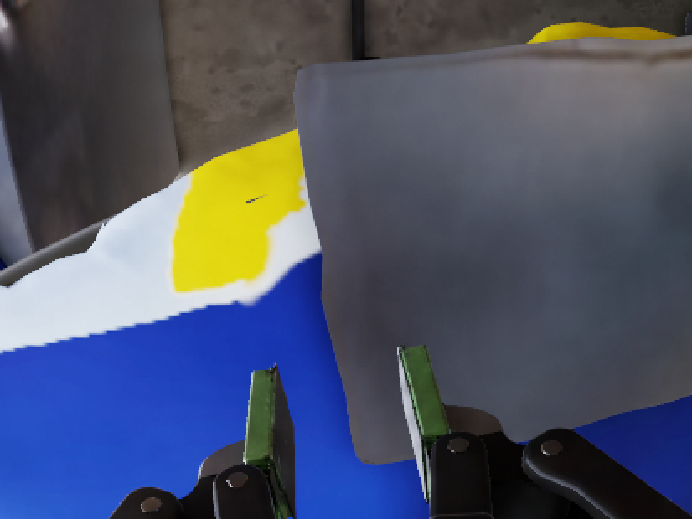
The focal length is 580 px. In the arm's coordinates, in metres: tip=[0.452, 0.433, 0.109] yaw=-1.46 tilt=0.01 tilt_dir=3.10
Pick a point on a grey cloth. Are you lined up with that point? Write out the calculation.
Grey cloth: at (592, 290)
Where the gripper would land: (337, 332)
Offset right in the image ~ 0.087 m
Offset up in the image ~ -0.001 m
Image right, in the arm's axes = (cos(yaw), sin(yaw)) = (cos(-1.46), sin(-1.46)) = (0.111, -0.994)
Image up, in the arm's axes = (-sin(yaw), cos(yaw)) = (0.994, 0.111)
Move = offset right * image right + offset up * image up = 0.087 * (0.111, -0.994) + (-0.001) * (0.994, 0.111) = (0.009, -0.087) m
Goal = tip + move = (0.452, 0.433) + (0.009, -0.087) = (0.461, 0.346) m
Length of the move = sqrt(0.009**2 + (-0.087)**2) = 0.087 m
Lined up (within 0.02 m)? 0.087 >= 0.02, so no
